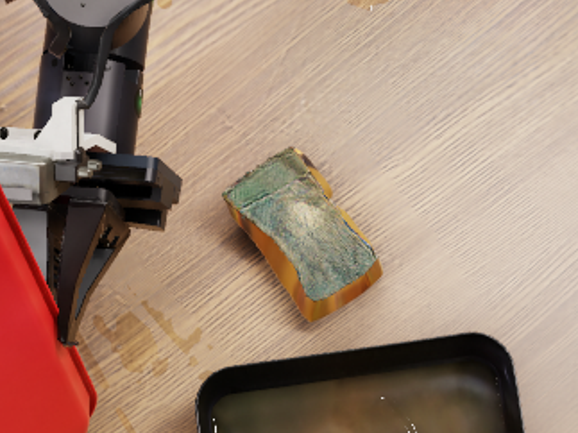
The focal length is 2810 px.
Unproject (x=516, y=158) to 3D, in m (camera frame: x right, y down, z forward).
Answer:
(0.136, -0.035, 1.688)

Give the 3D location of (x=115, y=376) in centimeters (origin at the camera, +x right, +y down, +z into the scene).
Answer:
(-10.3, 9.5, 165.6)

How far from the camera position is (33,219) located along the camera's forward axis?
4.930 feet

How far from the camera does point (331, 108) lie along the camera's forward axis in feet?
5.569

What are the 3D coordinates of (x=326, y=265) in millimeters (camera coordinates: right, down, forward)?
(22, 29, 1641)

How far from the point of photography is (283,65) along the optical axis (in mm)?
1705

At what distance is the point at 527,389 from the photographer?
165.0 centimetres

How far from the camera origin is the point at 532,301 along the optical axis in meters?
1.664

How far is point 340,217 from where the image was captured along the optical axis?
5.439 feet

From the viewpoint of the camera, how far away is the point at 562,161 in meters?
1.687

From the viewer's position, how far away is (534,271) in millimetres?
1669

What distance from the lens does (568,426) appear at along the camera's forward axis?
1.644 metres
